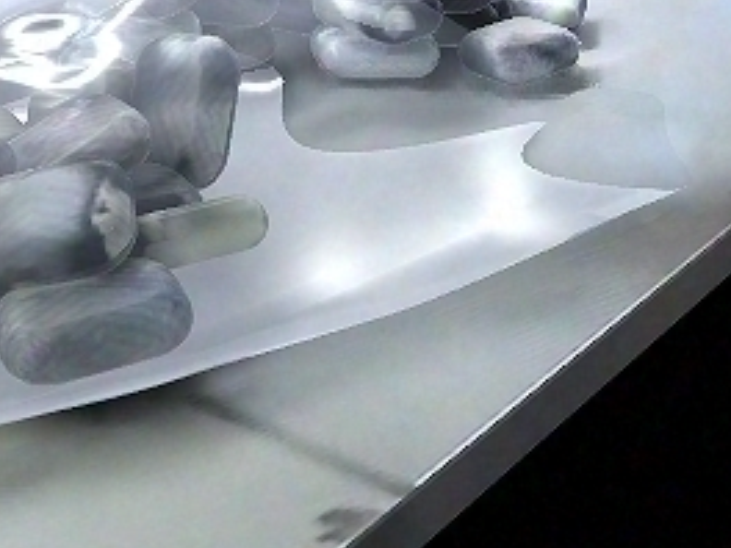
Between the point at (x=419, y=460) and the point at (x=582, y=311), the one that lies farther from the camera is the point at (x=582, y=311).
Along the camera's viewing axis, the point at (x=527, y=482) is 174.9 centimetres out.
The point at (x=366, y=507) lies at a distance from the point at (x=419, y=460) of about 2.9 centimetres.
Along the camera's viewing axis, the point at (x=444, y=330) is 52.5 centimetres out.
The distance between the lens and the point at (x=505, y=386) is 49.5 centimetres.
